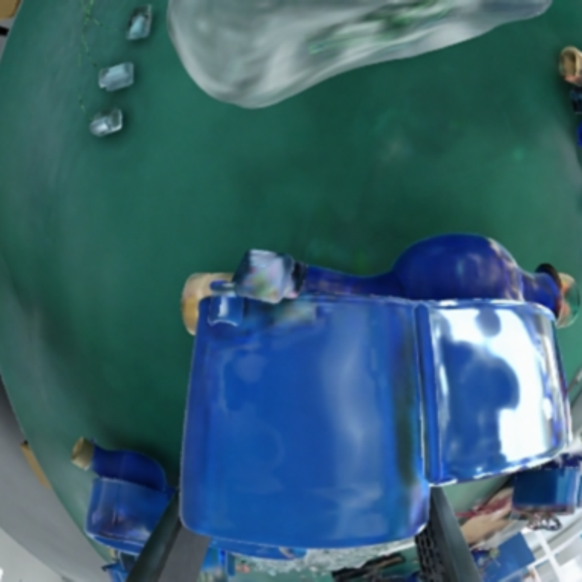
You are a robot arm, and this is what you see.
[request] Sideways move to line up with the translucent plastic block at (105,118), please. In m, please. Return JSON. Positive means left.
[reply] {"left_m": 0.124}
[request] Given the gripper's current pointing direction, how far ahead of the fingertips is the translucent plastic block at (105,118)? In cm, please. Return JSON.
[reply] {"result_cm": 7.8}
